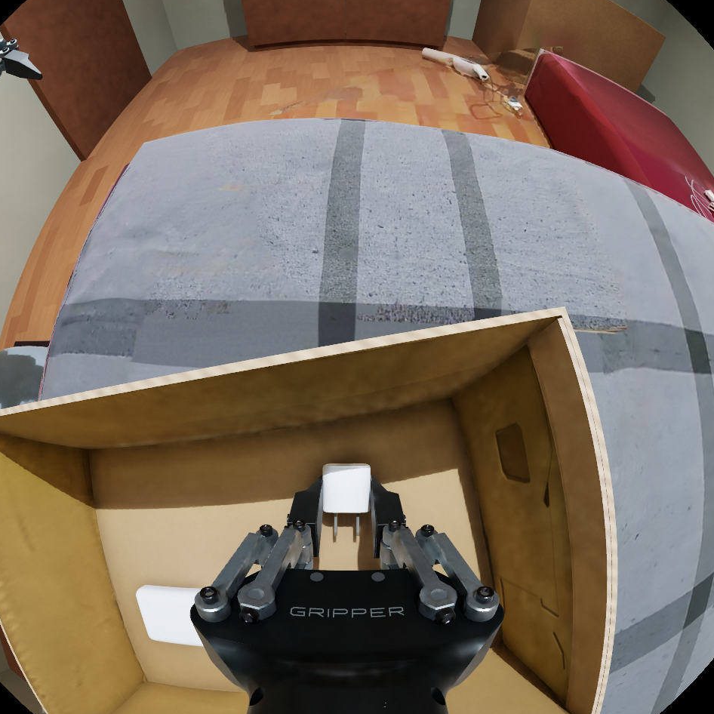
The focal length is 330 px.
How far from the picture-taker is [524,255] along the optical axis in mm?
265

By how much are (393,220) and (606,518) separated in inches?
10.33

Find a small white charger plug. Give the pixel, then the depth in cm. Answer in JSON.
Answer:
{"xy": [342, 497], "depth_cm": 16.8}

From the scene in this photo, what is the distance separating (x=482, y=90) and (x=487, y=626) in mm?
1827

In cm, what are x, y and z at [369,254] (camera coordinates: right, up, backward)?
(1.0, 8.3, -25.7)

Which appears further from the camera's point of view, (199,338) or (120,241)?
(120,241)

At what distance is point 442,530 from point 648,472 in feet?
0.696

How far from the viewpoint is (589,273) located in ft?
0.868

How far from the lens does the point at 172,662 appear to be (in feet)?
0.477

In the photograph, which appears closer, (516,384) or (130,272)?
(516,384)

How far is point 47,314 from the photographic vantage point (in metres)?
0.717

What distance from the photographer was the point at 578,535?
0.100m

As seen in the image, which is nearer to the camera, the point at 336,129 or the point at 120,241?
the point at 120,241

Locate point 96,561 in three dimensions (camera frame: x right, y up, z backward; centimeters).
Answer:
(-19.4, -15.6, -15.7)

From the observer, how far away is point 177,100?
108.1cm

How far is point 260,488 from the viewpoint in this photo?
196 millimetres

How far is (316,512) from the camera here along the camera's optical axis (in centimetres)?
13.4

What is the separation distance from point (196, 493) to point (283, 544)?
0.128 m
